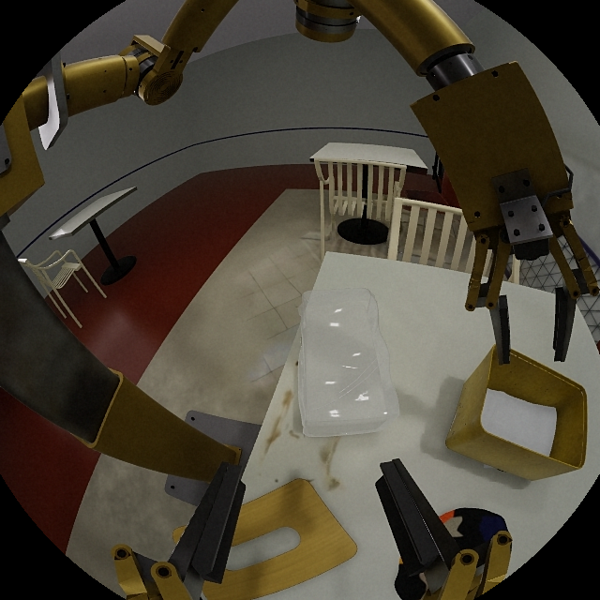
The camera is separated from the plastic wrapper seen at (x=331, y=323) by 29.9 centimeters.
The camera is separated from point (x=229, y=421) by 95.0 centimeters.
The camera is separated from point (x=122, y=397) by 32.4 centimeters.
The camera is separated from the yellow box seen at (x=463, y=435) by 19.9 centimeters.
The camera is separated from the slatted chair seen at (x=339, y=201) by 136.6 centimeters.
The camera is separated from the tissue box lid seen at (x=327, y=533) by 18.0 centimeters.
